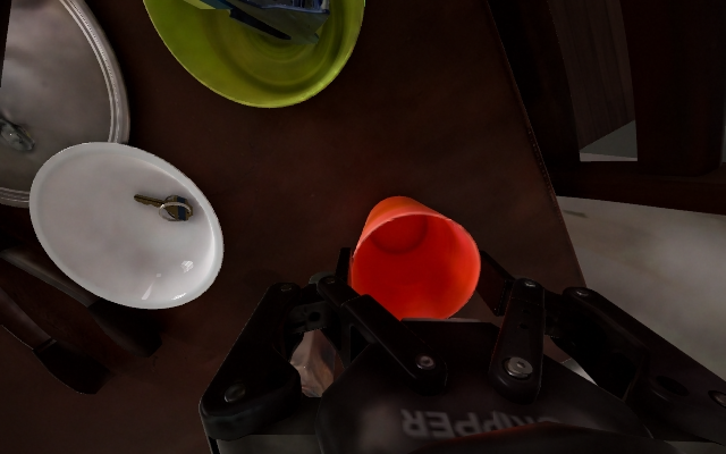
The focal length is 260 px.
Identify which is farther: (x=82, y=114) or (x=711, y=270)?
(x=711, y=270)

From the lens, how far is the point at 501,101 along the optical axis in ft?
0.678

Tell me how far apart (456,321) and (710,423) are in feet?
0.202

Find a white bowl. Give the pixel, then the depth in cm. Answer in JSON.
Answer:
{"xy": [100, 184], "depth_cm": 20.6}

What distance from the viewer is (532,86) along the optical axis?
263 millimetres

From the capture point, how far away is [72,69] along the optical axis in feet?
0.594

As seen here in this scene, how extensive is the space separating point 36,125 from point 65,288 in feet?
0.445

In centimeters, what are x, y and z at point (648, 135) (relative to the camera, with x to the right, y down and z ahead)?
(22.1, -7.1, 19.9)

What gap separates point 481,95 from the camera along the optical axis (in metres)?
0.205

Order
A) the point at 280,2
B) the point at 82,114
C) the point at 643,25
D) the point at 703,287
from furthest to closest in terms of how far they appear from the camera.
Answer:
the point at 703,287 > the point at 82,114 > the point at 643,25 > the point at 280,2

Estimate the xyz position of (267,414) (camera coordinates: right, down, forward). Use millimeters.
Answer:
(-24, 47, 65)

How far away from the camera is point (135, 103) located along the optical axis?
197mm

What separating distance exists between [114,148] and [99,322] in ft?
0.543

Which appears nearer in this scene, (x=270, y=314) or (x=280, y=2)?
(x=270, y=314)

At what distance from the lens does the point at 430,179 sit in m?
0.226

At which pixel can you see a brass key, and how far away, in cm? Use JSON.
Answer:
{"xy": [180, 211], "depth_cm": 21.9}

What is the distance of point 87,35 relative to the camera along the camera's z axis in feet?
0.579

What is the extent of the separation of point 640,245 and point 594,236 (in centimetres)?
6.3

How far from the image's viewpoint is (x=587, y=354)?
10.7 cm
